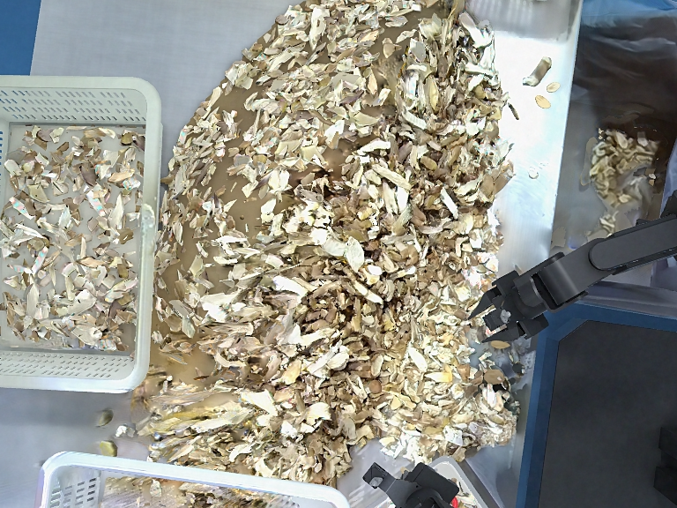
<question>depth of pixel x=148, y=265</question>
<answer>Maybe 1.49 m.</answer>
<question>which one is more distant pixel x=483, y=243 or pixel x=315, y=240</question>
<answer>Pixel x=483, y=243 sits farther back.</answer>
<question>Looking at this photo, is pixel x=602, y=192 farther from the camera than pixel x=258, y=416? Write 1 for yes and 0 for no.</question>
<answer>1</answer>
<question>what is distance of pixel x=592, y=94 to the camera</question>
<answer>I'd say 2.12 m.</answer>
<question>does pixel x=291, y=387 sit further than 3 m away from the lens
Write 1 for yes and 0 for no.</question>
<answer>0</answer>
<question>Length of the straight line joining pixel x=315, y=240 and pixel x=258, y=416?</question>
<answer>About 0.36 m, straight-line.</answer>
